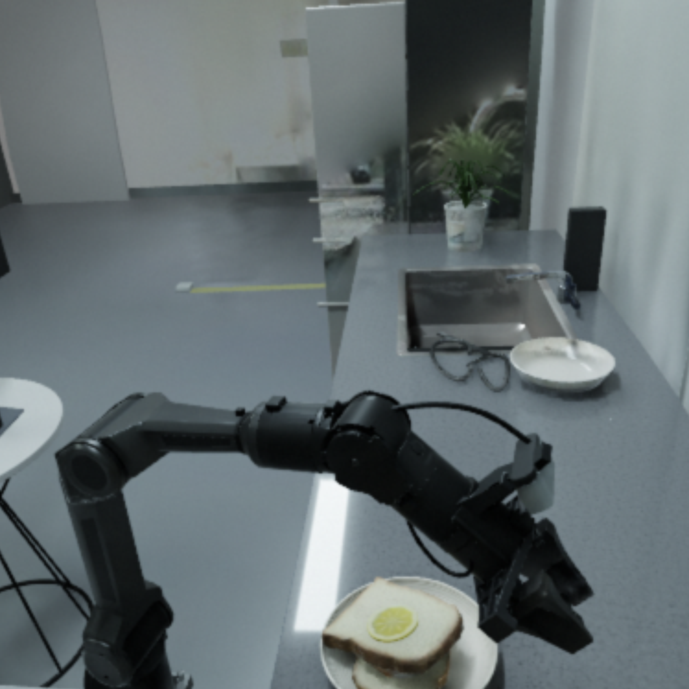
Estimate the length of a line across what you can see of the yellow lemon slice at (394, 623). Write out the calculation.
Physical size ~ 5.8 cm
Opposite edges: (367, 623), (418, 623)
Size in pixels = 418 - 367 = 51 px
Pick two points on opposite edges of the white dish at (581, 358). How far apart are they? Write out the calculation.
Physical size ~ 19.4 cm
Opposite edges: (512, 364), (614, 364)
Size in pixels = 614 - 512 = 102 px
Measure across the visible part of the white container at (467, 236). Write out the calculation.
Physical size ~ 26.6 cm
Opposite edges: (460, 252), (468, 162)
Size in pixels = sqrt((468 - 460)**2 + (252 - 162)**2) = 90 px
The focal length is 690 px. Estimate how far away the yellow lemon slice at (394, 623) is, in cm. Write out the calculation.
Depth = focal length * physical size / size in pixels = 690 * 5.8 / 51 = 78.5 cm
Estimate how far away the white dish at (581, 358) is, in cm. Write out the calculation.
Depth = focal length * physical size / size in pixels = 690 * 19.4 / 102 = 131.2 cm
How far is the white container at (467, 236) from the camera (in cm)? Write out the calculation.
Depth = focal length * physical size / size in pixels = 690 * 26.6 / 90 = 203.9 cm
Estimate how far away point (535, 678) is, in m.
0.750
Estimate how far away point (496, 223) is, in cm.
231.4
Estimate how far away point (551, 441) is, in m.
1.163
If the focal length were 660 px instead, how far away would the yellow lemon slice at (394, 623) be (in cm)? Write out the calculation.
Depth = focal length * physical size / size in pixels = 660 * 5.8 / 51 = 75.1 cm
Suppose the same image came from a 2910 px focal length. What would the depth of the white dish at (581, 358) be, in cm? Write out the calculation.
Depth = focal length * physical size / size in pixels = 2910 * 19.4 / 102 = 553.5 cm
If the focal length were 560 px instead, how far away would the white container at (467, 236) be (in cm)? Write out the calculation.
Depth = focal length * physical size / size in pixels = 560 * 26.6 / 90 = 165.5 cm
